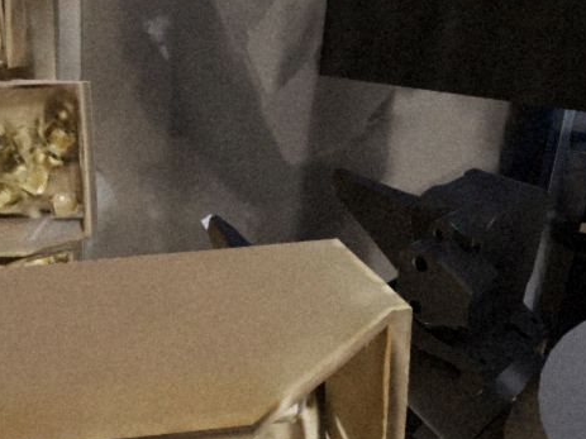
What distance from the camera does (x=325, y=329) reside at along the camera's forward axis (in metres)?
0.14

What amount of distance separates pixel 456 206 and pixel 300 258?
0.08 metres

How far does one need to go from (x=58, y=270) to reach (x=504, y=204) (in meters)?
0.16

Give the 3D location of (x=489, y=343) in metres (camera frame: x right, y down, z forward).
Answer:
(0.080, 0.052, 0.257)

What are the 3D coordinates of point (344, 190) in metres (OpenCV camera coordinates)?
(0.029, -0.016, 0.362)

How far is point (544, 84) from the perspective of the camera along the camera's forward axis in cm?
42.7

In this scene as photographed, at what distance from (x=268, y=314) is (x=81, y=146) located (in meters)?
0.40

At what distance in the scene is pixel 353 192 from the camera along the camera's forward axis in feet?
1.18

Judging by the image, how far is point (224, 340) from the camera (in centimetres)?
13.1

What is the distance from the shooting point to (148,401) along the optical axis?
10.7cm

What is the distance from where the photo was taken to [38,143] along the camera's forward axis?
0.54 m

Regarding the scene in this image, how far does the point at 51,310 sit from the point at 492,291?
0.17 meters

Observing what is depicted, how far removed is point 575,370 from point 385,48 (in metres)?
0.64

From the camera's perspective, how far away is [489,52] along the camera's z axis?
0.51 m

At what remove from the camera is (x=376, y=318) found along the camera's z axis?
143 mm

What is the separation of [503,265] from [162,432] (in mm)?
178

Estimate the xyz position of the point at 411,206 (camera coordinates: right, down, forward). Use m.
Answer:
(0.063, -0.006, 0.337)

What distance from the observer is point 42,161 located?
0.54 metres
